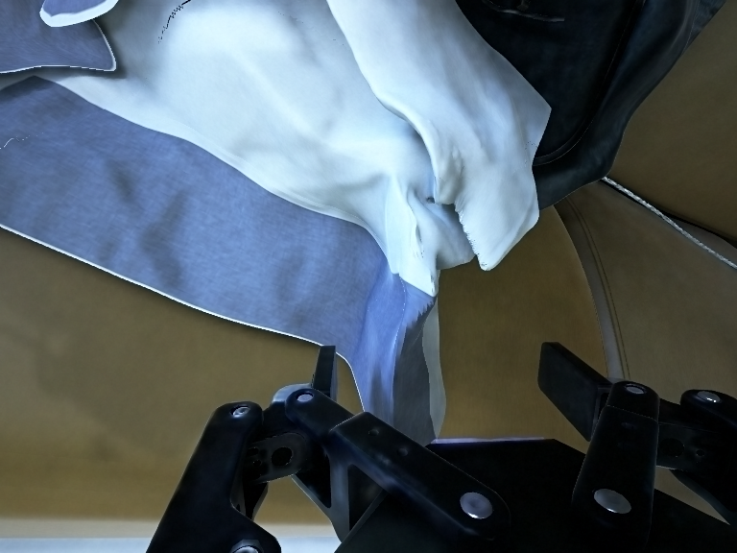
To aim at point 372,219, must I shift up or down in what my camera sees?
up

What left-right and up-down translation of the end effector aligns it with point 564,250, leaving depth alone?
right: 17.6 centimetres, up: 1.4 centimetres

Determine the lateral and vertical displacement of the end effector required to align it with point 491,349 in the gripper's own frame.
right: 6.8 centimetres, down: 4.7 centimetres

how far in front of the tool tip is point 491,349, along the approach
9.9 centimetres

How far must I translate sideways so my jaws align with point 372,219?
left: 2.6 centimetres

